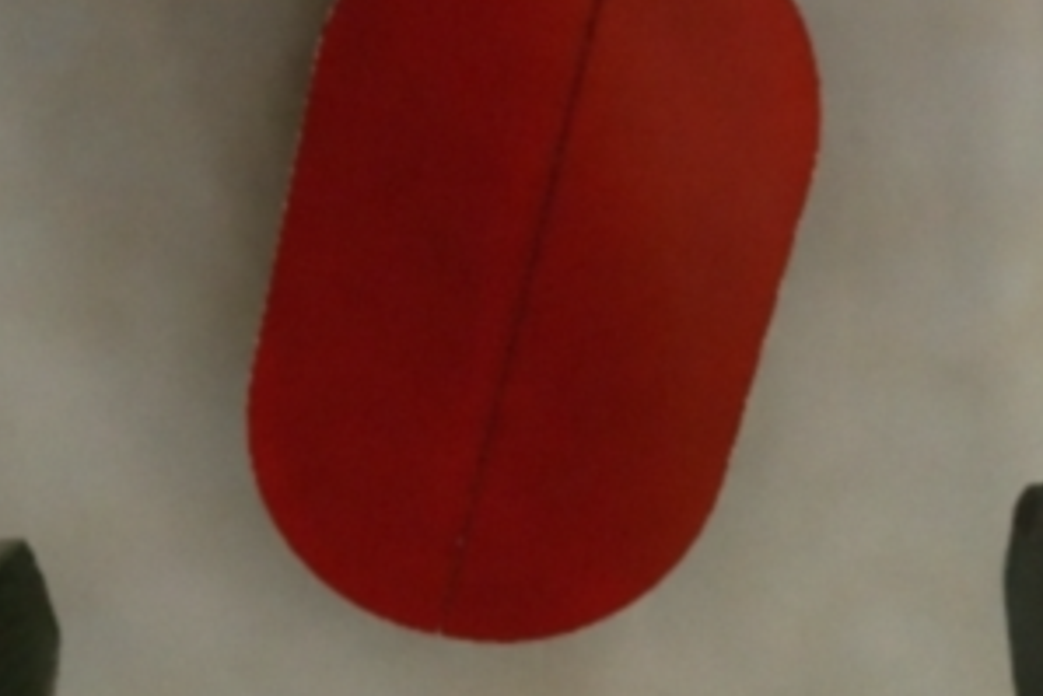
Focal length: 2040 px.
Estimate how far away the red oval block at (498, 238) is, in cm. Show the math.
True size ≈ 4.0 cm
Edges: (287, 185), (774, 307)
Size in pixels = √((774 − 287)² + (307 − 185)²) = 502 px
Distance = focal length × true size ÷ size in pixels = 2040 × 4.0 ÷ 502 = 16.3 cm
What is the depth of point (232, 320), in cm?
19.6
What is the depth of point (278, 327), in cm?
16.2
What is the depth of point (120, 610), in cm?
20.6
